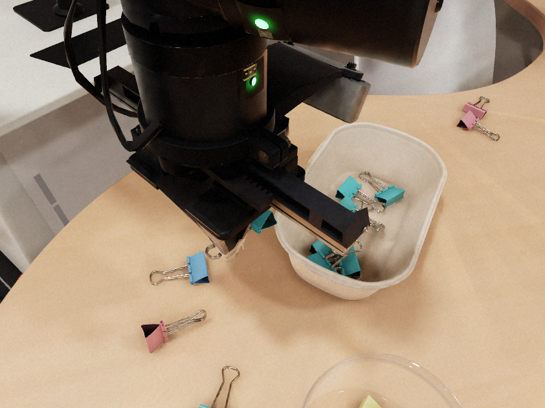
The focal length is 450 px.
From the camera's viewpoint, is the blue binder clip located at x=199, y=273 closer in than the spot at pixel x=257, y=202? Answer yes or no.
No.
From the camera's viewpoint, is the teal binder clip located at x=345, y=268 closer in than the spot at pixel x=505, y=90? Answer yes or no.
Yes.
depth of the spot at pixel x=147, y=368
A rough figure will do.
Around 13 inches.
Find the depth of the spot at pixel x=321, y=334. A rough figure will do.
Around 14 inches.
